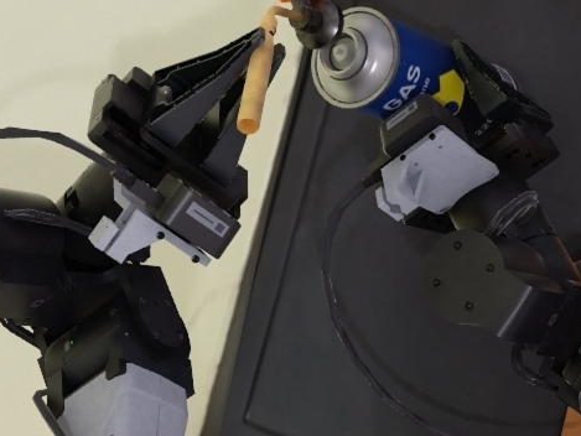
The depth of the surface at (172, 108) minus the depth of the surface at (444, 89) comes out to -16.2 cm.
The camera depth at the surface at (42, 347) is 84.0 cm.
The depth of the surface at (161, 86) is 81.4 cm.
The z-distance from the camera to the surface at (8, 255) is 77.1 cm.
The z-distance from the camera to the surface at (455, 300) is 83.3 cm.
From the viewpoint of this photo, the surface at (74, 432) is 77.4 cm away.
